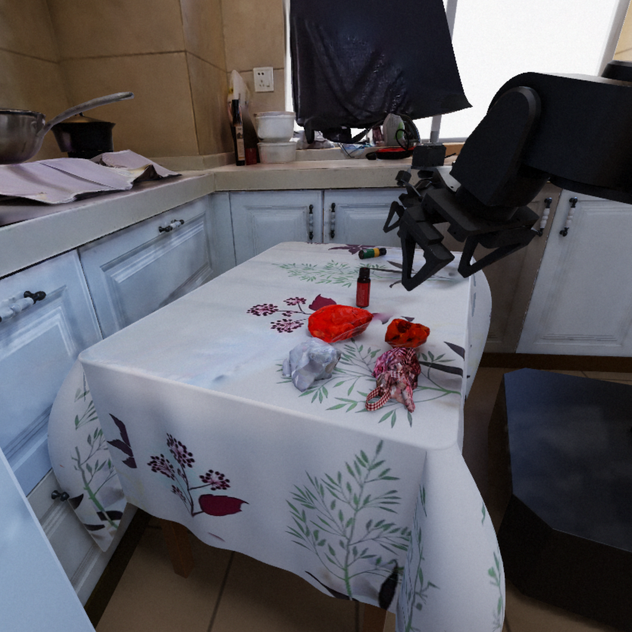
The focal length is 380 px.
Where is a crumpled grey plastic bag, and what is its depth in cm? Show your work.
Position in the image: (319, 355)
Endpoints: (289, 354), (331, 376)
Size in pixels = √((331 − 289)² + (376 − 354)²) = 47 px
Physical size ≈ 6.4 cm
Distance from the camera = focal length × physical size / size in pixels = 380 × 6.4 / 47 = 51.7 cm
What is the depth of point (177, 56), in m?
1.37
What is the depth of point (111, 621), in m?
0.82
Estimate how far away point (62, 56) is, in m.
1.43
